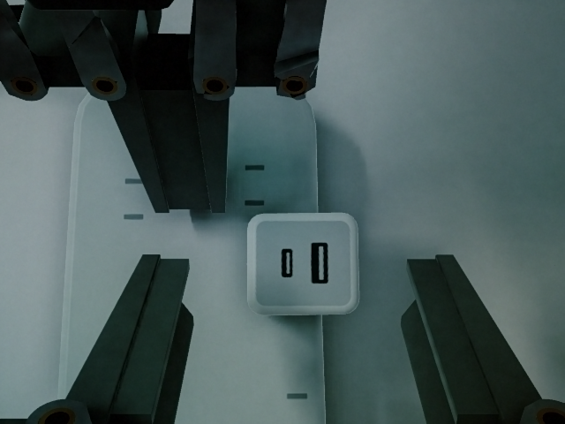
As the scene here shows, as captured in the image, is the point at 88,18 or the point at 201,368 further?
the point at 201,368

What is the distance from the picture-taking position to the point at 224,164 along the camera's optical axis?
19.3 centimetres

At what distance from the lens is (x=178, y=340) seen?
164 millimetres

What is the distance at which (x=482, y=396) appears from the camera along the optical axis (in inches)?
4.92

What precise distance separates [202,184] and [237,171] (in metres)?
0.03

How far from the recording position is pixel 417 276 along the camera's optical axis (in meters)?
0.16

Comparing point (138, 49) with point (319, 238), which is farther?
point (319, 238)

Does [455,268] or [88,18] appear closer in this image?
[88,18]

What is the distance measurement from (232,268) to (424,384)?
0.09 m

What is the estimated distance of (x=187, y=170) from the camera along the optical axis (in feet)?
0.65

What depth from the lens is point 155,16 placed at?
230mm

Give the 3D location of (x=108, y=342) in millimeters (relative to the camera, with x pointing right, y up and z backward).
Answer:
(-37, -27, -138)

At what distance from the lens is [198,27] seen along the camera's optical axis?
5.67 inches

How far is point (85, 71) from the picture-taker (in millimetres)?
154

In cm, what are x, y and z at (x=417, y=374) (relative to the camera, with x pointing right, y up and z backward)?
(3.2, -3.9, -15.7)

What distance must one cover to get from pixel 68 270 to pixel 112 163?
4.0cm

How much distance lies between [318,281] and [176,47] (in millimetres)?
80
